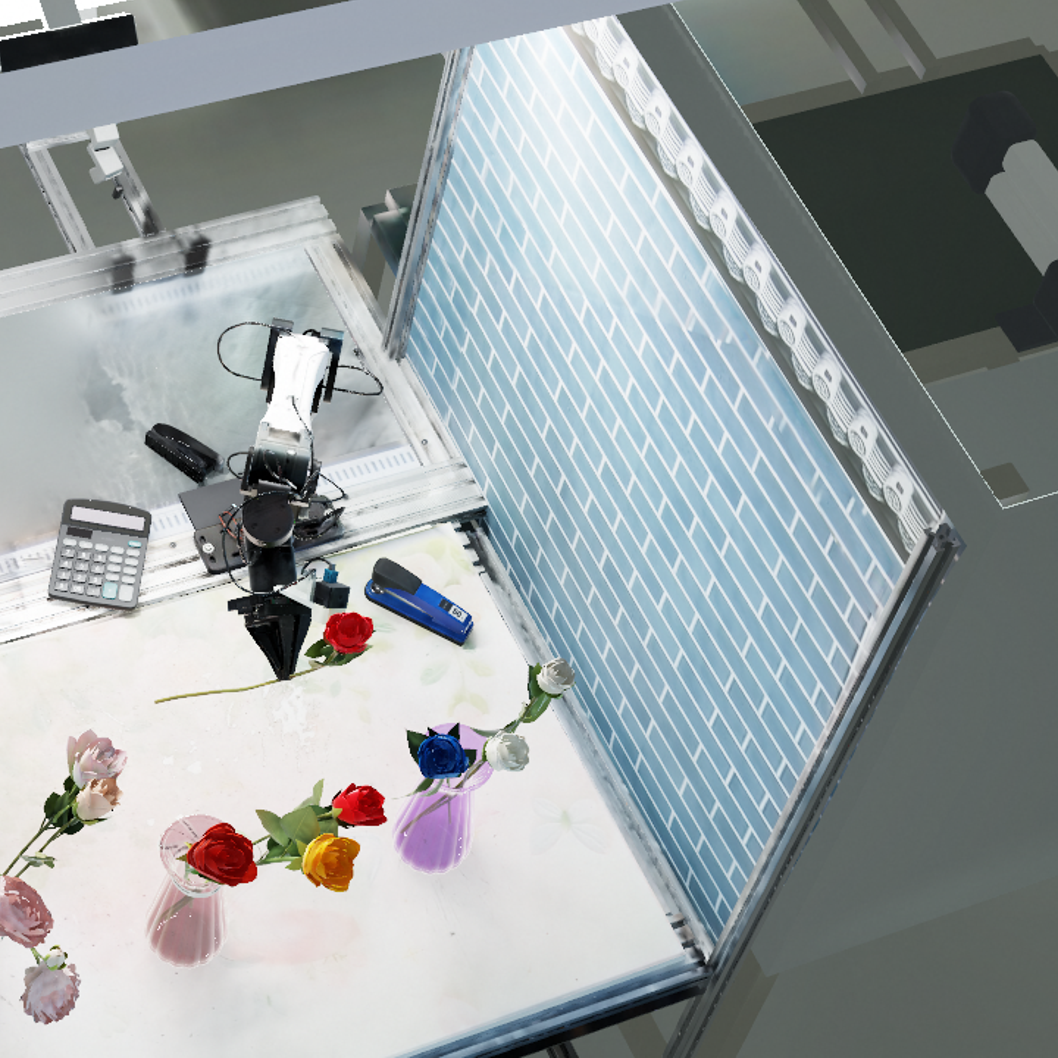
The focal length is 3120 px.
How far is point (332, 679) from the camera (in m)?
4.119
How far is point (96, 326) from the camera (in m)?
4.421
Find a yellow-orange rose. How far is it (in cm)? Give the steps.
Location: (299, 833)
Opposite edges: (294, 871), (315, 814)
Size in pixels = sqrt((315 - 294)**2 + (871 - 814)**2) = 61 px
Real size ~ 6.9 cm
Distance = focal length * real size / size in pixels = 3120 * 6.9 / 61 = 352.9 cm
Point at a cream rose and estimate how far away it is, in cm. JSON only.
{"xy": [94, 801], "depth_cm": 345.6}
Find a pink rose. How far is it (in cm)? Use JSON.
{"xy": [47, 982], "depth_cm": 336.8}
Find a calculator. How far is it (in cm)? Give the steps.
Location: (100, 562)
Opposite edges: (56, 545), (145, 561)
Size in pixels = sqrt((145 - 56)**2 + (561 - 545)**2) = 90 px
Real size ~ 12.1 cm
Distance = focal length * real size / size in pixels = 3120 * 12.1 / 90 = 419.5 cm
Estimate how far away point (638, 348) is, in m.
3.756
